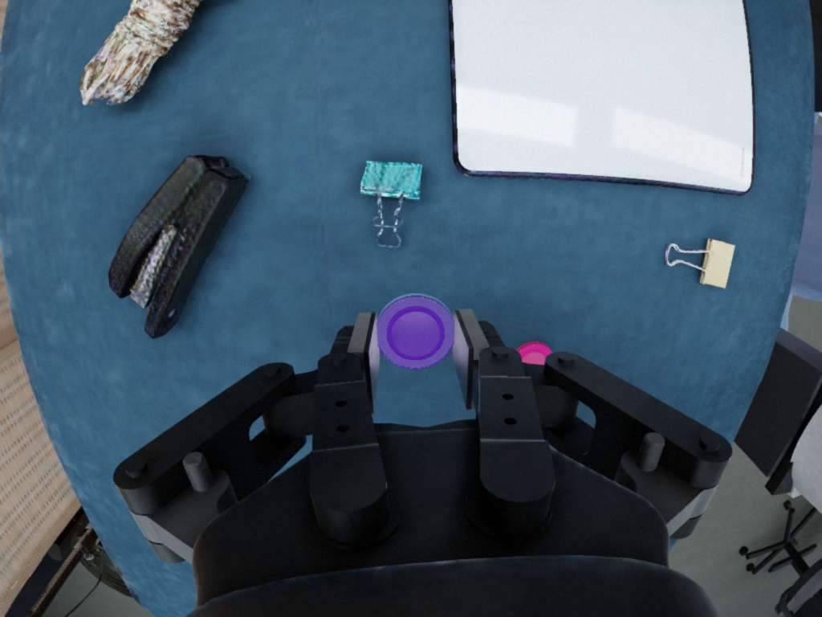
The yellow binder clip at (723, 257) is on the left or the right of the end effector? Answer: The yellow binder clip at (723, 257) lies to the gripper's right.
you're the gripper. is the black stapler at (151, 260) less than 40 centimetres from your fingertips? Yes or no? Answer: Yes.
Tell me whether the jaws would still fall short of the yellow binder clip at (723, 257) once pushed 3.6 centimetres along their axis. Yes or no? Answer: Yes.
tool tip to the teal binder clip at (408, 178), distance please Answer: The teal binder clip at (408, 178) sits 10.5 centimetres from the gripper's fingertips.
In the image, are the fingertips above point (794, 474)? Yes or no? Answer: Yes.
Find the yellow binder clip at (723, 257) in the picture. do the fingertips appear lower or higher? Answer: The fingertips are lower in the picture.
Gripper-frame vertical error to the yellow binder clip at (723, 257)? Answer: In the gripper frame, the vertical correction needed to align with the yellow binder clip at (723, 257) is 1.9 centimetres up.
